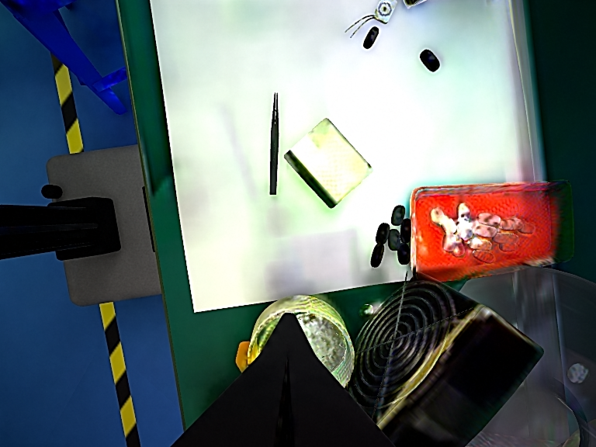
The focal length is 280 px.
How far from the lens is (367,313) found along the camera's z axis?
25.9 centimetres

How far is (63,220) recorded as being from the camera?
25.52 inches

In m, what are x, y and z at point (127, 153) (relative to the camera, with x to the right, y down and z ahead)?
(-0.509, -0.210, 0.824)

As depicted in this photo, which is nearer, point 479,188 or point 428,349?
point 428,349

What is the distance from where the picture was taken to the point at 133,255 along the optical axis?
83.4cm

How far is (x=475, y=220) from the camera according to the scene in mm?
266

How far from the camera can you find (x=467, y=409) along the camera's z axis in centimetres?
17.1

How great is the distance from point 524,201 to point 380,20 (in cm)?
22.0

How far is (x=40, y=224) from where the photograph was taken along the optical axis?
58.7 centimetres

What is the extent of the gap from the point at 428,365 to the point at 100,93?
3.668 ft

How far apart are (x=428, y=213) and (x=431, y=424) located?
0.553 ft

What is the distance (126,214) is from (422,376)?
89.2cm

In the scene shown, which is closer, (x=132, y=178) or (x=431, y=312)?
(x=431, y=312)

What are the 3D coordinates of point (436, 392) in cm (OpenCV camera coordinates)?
(8.6, 10.5, 17.2)

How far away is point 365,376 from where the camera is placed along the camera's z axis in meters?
0.22

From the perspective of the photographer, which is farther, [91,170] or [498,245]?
[91,170]

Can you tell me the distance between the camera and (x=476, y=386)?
17.0 cm

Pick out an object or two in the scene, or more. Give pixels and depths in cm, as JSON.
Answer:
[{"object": "red rectangular container", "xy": [538, 247], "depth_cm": 26.9}, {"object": "blue stool", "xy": [43, 18], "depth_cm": 63.0}, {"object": "black tweezers", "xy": [273, 139], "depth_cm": 25.2}, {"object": "cream block", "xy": [337, 170], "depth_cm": 24.4}]
